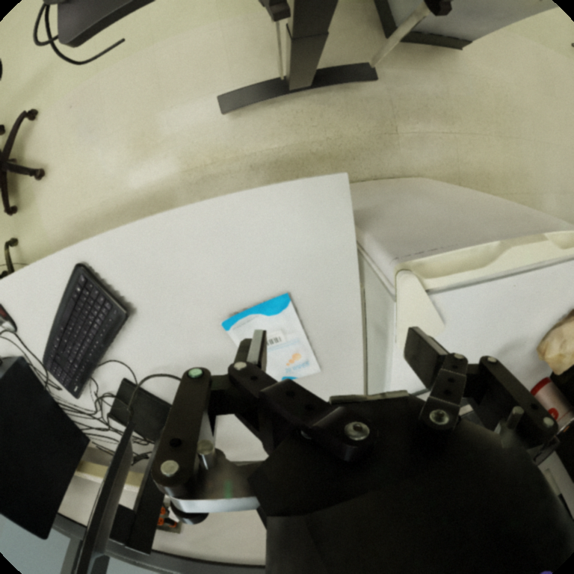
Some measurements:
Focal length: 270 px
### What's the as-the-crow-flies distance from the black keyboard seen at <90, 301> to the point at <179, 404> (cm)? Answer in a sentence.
The real-world distance between the black keyboard seen at <90, 301> and the point at <179, 404> is approximately 50.6 centimeters.

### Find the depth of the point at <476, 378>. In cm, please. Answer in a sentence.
The point at <476, 378> sits 10.0 centimeters from the camera.

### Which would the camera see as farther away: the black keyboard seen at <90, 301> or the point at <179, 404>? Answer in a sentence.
Looking at the black keyboard seen at <90, 301> and the point at <179, 404>, the one further back is the black keyboard seen at <90, 301>.

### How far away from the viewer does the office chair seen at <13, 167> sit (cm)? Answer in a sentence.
The distance from the camera to the office chair seen at <13, 167> is 76.0 centimeters.

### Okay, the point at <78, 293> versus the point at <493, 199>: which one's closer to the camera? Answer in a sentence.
Looking at the point at <78, 293> and the point at <493, 199>, the camera sits closer to the point at <78, 293>.

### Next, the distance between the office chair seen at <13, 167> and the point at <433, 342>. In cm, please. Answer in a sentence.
A straight line from the office chair seen at <13, 167> to the point at <433, 342> would be 172.9 centimeters long.

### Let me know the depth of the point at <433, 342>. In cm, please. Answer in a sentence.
The camera is separated from the point at <433, 342> by 12.7 centimeters.

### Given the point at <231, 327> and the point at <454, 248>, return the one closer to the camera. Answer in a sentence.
Of the point at <231, 327> and the point at <454, 248>, the shallower in depth is the point at <454, 248>.

